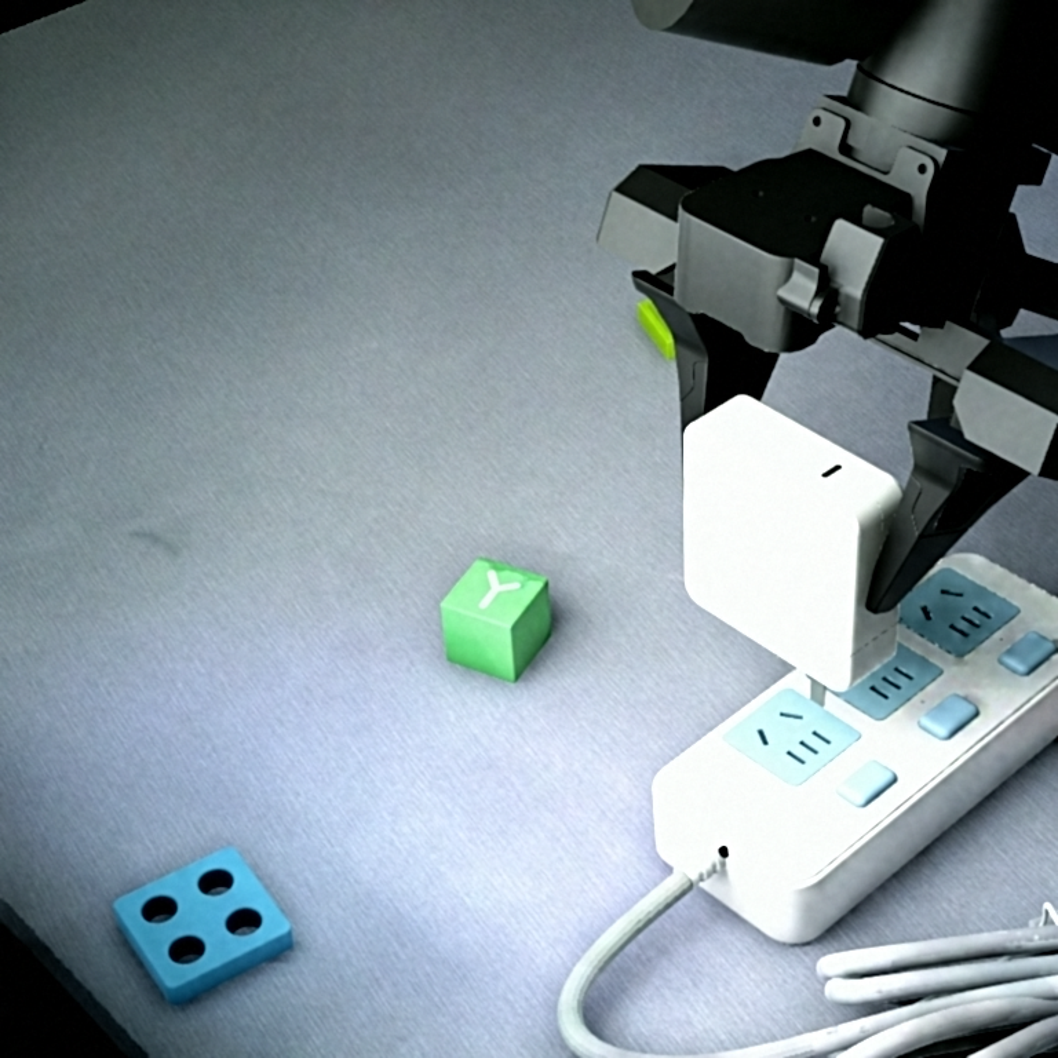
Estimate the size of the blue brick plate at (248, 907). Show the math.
True span ≈ 4.6 cm
Edges: (139, 956), (267, 892)
Apparent span = √((267 - 139)² + (956 - 892)²) = 143 px
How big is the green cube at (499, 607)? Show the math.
True span ≈ 4.0 cm
Edges: (479, 672), (513, 567)
Apparent span = √((513 - 479)² + (672 - 567)²) = 110 px
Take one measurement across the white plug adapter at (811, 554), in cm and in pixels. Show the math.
True span ≈ 8.9 cm
Edges: (684, 445), (897, 627)
Apparent span = √((897 - 684)² + (627 - 445)²) = 280 px
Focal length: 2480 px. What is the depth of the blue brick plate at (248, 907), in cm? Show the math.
Distance from the camera = focal length · true span / apparent span = 2480 · 4.6 / 143 = 79.8 cm
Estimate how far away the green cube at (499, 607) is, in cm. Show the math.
Distance from the camera = focal length · true span / apparent span = 2480 · 4.0 / 110 = 90.2 cm
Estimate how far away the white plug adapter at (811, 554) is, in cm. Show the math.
Distance from the camera = focal length · true span / apparent span = 2480 · 8.9 / 280 = 78.8 cm
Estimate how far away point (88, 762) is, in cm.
88.3
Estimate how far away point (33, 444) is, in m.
1.025
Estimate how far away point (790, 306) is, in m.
0.688
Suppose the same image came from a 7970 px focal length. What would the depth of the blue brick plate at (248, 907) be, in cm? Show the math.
Distance from the camera = focal length · true span / apparent span = 7970 · 4.6 / 143 = 256.4 cm
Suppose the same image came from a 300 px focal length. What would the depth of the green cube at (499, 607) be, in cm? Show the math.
Distance from the camera = focal length · true span / apparent span = 300 · 4.0 / 110 = 10.9 cm
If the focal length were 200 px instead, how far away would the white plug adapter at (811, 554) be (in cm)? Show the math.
Distance from the camera = focal length · true span / apparent span = 200 · 8.9 / 280 = 6.4 cm
